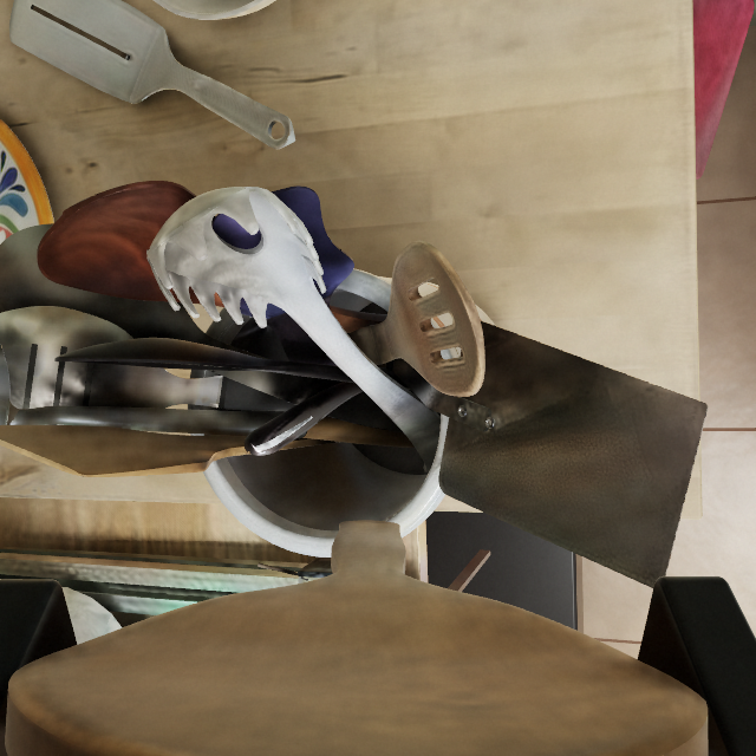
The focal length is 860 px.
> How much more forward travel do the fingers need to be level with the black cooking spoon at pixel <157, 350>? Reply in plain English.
Along the tool axis, the black cooking spoon at pixel <157, 350> sits beyond the tool tip by 9 inches.
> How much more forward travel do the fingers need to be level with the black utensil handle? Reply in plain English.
Along the tool axis, the black utensil handle sits beyond the tool tip by 11 inches.
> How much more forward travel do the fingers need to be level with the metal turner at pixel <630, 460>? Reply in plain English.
Along the tool axis, the metal turner at pixel <630, 460> sits beyond the tool tip by 7 inches.
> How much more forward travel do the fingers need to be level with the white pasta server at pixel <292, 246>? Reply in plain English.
Along the tool axis, the white pasta server sits beyond the tool tip by 10 inches.
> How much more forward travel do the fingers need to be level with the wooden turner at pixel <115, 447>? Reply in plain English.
Along the tool axis, the wooden turner at pixel <115, 447> sits beyond the tool tip by 8 inches.
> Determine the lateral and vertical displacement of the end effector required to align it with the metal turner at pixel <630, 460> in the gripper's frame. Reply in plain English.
To center the metal turner at pixel <630, 460> on the tool axis, the gripper moves 4 inches to the right and 4 inches down.
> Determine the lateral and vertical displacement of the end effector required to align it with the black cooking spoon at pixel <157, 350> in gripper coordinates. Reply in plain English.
The in-plane displacement from the gripper axis to the black cooking spoon at pixel <157, 350> amounts to 3 inches to the left and 4 inches down.
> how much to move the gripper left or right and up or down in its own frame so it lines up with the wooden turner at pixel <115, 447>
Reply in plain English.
In the end effector's frame, pointing the fingers straight at the wooden turner at pixel <115, 447> calls for a shift of 4 inches to the left and 5 inches down.
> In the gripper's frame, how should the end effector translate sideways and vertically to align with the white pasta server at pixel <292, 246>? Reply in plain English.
The in-plane displacement from the gripper axis to the white pasta server at pixel <292, 246> amounts to 1 inch to the left and 2 inches down.
